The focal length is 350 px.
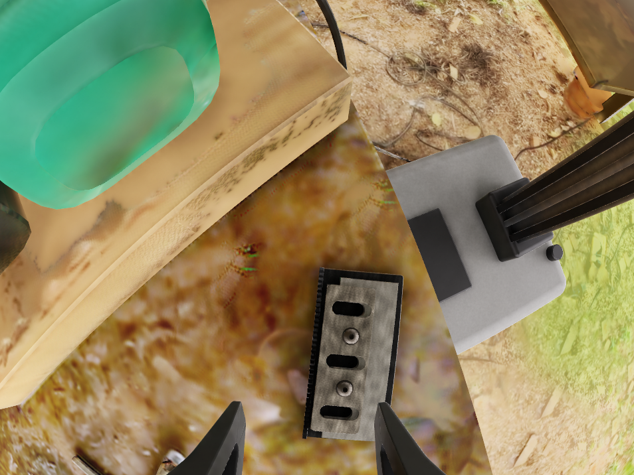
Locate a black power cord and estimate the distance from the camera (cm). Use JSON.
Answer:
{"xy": [325, 9], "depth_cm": 19.2}

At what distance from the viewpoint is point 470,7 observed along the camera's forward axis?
115.3cm

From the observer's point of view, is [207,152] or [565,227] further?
[565,227]

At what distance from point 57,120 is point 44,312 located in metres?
0.121

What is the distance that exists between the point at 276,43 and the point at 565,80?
1.500 m

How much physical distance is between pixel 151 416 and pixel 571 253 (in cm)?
122.9

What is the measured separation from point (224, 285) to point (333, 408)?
0.084 m

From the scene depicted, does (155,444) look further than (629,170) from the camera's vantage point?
No

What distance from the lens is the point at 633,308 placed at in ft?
2.973

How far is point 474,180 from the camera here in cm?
78.9

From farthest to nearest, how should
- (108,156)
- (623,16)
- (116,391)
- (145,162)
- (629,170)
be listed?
(623,16) → (629,170) → (116,391) → (145,162) → (108,156)

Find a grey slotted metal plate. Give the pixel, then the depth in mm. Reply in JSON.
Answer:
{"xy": [373, 335], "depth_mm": 163}

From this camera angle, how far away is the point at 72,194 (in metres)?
0.086

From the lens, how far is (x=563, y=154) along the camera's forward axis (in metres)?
1.019

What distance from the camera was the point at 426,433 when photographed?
0.161 meters

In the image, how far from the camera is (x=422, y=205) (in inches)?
30.61

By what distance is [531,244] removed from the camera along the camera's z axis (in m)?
0.670

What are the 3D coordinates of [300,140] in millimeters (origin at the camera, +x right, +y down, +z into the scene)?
(-9, -49, 173)

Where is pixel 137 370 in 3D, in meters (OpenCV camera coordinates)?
(-0.100, 0.075, 0.169)
